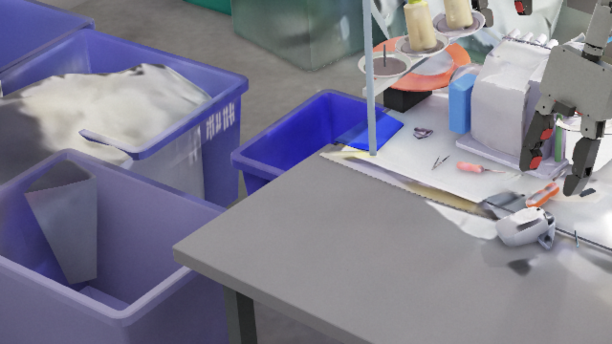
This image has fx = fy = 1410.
Q: Farther one, the thread cone at column 425, row 30 or the point at column 257, row 165?
A: the point at column 257, row 165
Q: What's the range from the camera to the rounded grey block at column 526, row 225 (centimetres)?
A: around 301 centimetres
Q: Find the depth of the point at column 258, row 322. Report lengths in centimetres.
A: around 407 centimetres
